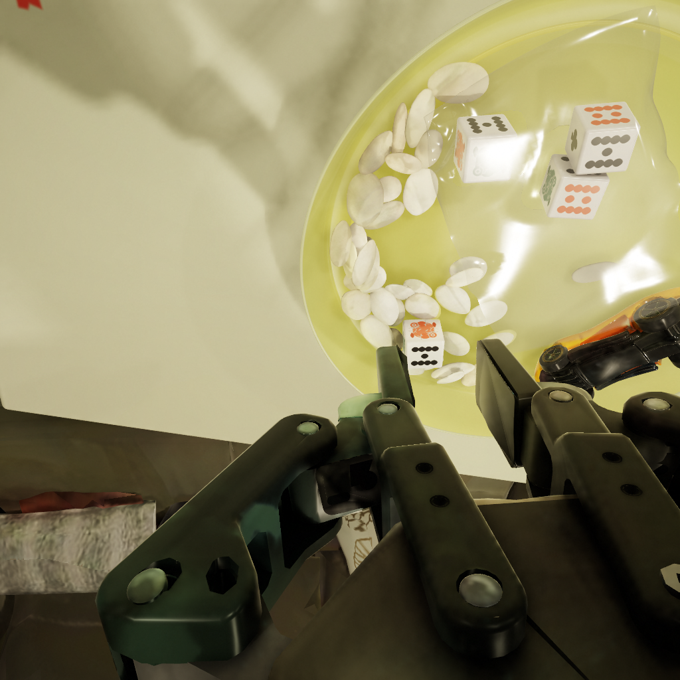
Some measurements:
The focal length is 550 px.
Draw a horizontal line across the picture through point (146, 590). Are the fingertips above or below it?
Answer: Above
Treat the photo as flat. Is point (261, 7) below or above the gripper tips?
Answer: Above
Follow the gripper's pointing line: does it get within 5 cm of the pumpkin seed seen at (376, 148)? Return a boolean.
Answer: False
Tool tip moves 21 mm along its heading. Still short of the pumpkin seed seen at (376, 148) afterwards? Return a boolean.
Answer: True
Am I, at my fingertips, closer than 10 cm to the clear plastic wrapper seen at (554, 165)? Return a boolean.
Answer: True
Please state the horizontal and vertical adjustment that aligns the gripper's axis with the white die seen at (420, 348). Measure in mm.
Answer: Right: 4 mm, then down: 14 mm
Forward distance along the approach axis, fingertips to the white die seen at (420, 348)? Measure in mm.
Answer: 54 mm
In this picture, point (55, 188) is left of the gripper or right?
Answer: Left
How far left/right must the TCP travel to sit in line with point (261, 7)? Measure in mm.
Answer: Left: 53 mm
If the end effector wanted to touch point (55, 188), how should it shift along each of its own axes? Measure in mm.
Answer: Left: 132 mm, then up: 50 mm, then forward: 52 mm
